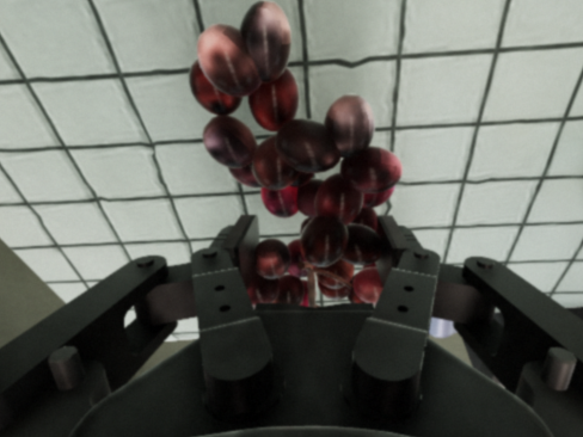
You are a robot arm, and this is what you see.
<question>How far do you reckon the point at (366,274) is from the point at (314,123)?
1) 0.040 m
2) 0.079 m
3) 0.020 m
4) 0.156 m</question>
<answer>2</answer>
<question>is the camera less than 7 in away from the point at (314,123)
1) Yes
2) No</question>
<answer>1</answer>
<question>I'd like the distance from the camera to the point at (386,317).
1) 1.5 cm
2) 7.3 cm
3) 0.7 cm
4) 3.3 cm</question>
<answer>2</answer>
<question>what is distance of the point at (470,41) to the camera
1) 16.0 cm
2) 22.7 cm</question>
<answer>1</answer>
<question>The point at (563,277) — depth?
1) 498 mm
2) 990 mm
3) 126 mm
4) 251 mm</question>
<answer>4</answer>
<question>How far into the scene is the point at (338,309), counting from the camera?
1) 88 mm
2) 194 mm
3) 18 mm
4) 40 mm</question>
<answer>1</answer>
